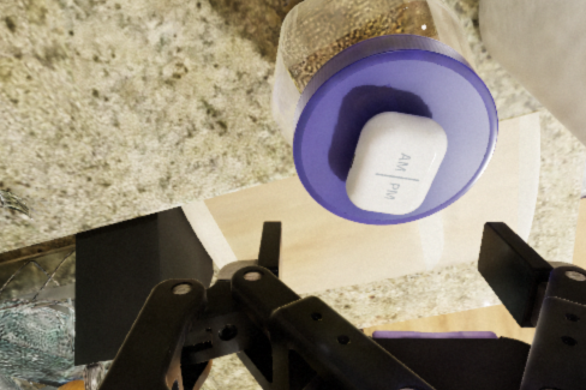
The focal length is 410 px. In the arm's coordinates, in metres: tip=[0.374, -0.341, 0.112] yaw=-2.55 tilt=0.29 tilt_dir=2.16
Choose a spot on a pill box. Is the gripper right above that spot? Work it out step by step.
Pill box: at (400, 181)
Where the gripper would land: (363, 161)
Error right in the image ≈ 0.020 m
Error up in the image ≈ -0.011 m
Image right, in the arm's axes = (cos(yaw), sin(yaw)) = (cos(-2.55), sin(-2.55)) = (-0.830, -0.558)
Image up, in the arm's axes = (-sin(yaw), cos(yaw)) = (0.558, -0.830)
Move = error right × image right + error up × image up = 0.020 × (-0.830, -0.558) + (-0.011) × (0.558, -0.830) = (-0.023, -0.002) m
Goal = tip + move = (0.374, -0.341) + (-0.023, -0.002) = (0.351, -0.343) m
Distance to move = √((-0.023)² + (-0.002)²) = 0.023 m
Lined up (within 0.02 m)? 0.023 ≥ 0.02, so no
